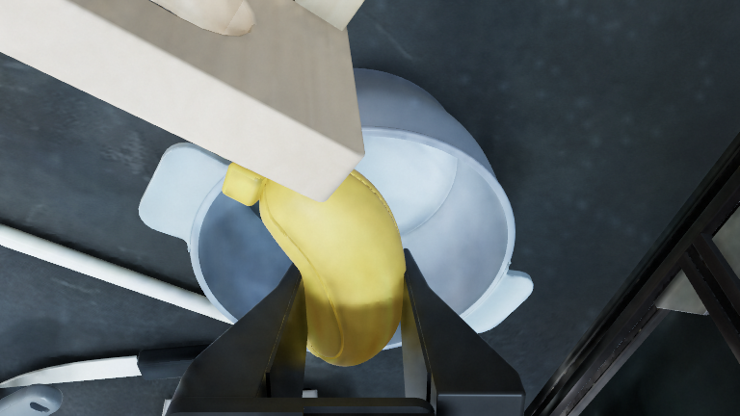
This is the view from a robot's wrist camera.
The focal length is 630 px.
Relative to the camera, the white rod at (x=90, y=264) sits at a depth of 29 cm.
In camera coordinates, the black utensil at (x=171, y=368) has a depth of 34 cm.
The depth of the spot at pixel (x=400, y=120) is 20 cm.
Of the spot at pixel (x=696, y=167) and the spot at pixel (x=348, y=127), the one sitting further away is the spot at pixel (x=696, y=167).
For the spot at pixel (x=471, y=173) versus the spot at pixel (x=242, y=382), the deeper object is the spot at pixel (x=471, y=173).
The estimated depth of the spot at pixel (x=408, y=89) from the camera is 23 cm.
Looking through the camera, the spot at pixel (x=392, y=286) is about 19 cm away.
